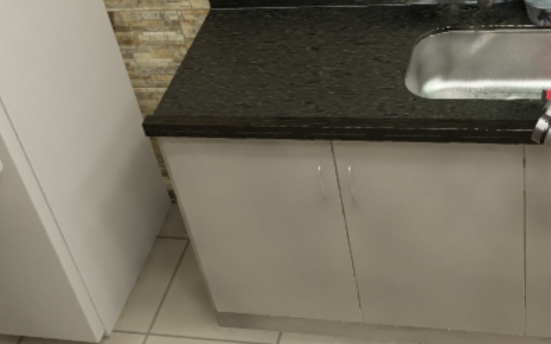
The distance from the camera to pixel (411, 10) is 2.8 m.
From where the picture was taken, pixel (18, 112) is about 2.6 m away.
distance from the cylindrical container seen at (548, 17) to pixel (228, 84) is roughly 0.9 m
